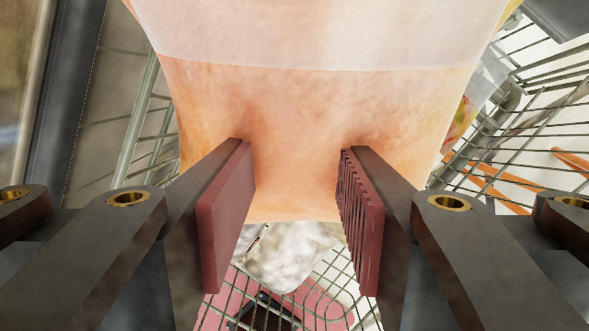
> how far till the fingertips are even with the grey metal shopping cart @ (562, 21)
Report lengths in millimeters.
267 mm in the pointing direction.
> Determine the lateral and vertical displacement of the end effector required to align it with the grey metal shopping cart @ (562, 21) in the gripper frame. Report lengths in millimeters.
300 mm right and 83 mm up, then it's aligned.
